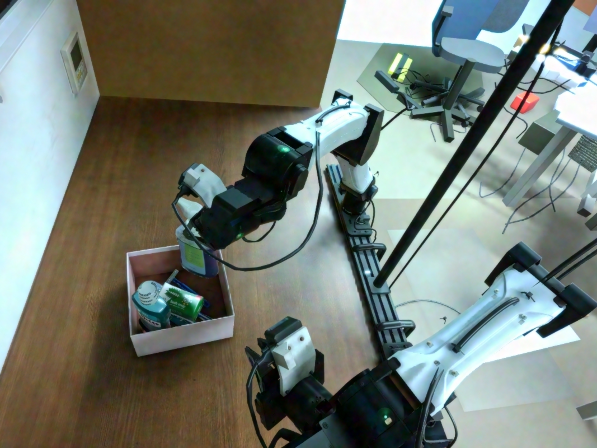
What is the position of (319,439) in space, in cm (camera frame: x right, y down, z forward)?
(2.0, 21.3, 37.3)

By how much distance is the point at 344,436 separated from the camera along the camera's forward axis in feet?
1.268

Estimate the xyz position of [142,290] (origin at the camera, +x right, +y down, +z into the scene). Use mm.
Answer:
(-267, 114, 628)

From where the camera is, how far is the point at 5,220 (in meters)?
0.678

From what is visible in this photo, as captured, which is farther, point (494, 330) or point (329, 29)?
point (329, 29)

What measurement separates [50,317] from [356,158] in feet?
2.260

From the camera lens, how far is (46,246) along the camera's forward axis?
0.847 metres

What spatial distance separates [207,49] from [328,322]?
37.06 inches

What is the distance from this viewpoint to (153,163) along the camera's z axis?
3.579ft

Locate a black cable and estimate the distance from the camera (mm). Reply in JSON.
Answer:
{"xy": [543, 62], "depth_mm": 504}

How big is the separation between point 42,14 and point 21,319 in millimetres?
678

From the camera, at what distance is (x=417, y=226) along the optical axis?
0.742m

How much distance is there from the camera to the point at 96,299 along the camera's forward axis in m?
0.785

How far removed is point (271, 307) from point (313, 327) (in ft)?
0.345

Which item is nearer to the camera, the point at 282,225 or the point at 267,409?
the point at 267,409

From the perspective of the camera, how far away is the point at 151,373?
2.324ft

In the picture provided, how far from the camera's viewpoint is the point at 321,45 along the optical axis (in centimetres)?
126.4
